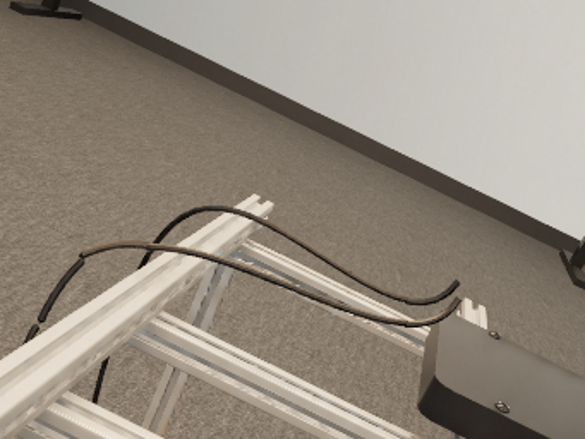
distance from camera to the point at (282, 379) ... 17.8 inches
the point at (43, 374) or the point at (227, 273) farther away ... the point at (227, 273)
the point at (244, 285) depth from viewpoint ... 79.4 inches
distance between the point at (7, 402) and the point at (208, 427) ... 42.8 inches
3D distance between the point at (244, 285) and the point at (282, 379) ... 61.9 inches
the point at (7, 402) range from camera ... 11.3 inches
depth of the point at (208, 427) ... 52.5 inches
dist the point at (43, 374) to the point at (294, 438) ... 45.6 inches
